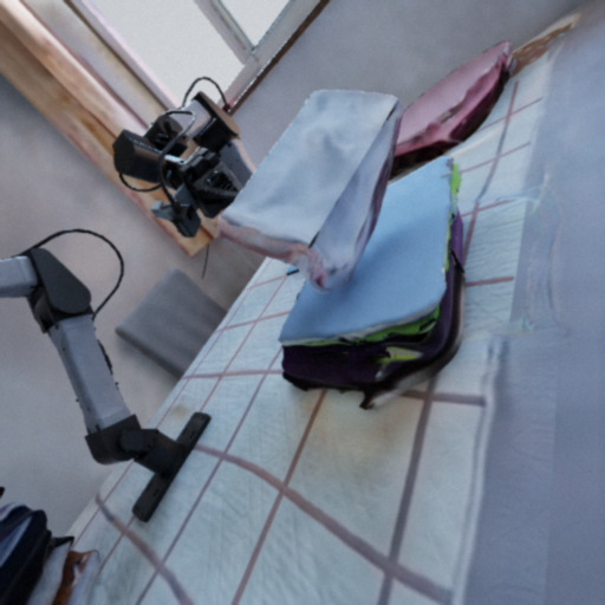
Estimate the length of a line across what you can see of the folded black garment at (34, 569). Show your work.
Real size ≈ 3.5 cm
Opposite edges: (23, 562), (43, 575)
Apparent size = √((43 − 23)² + (575 − 562)²) = 24 px
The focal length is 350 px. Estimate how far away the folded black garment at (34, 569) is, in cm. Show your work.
Depth = focal length × real size / apparent size = 350 × 3.5 / 24 = 51.0 cm
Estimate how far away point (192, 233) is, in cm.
57.5
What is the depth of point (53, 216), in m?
1.736
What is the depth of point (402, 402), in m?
0.412
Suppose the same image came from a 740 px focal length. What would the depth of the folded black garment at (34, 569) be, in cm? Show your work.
Depth = focal length × real size / apparent size = 740 × 3.5 / 24 = 107.9 cm
